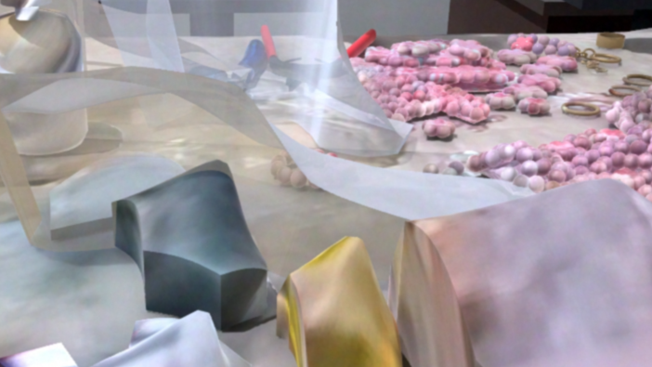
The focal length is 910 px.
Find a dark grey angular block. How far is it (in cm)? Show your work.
Pixel: (156, 226)
Edge pixels: (142, 276), (250, 234)
Apparent size = sqrt((250 - 142)^2 + (276 - 234)^2) = 116 px
True size: about 4.4 cm
Distance = focal length * true size / apparent size = 910 * 4.4 / 116 = 34.5 cm
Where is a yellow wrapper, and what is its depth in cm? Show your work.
Pixel: (354, 315)
Edge pixels: (293, 356), (393, 317)
Apparent size = sqrt((393 - 293)^2 + (356 - 317)^2) = 107 px
True size: about 3.6 cm
Distance = focal length * true size / apparent size = 910 * 3.6 / 107 = 30.6 cm
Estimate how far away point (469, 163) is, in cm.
45.5
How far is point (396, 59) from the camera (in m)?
0.603
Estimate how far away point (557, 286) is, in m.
0.251
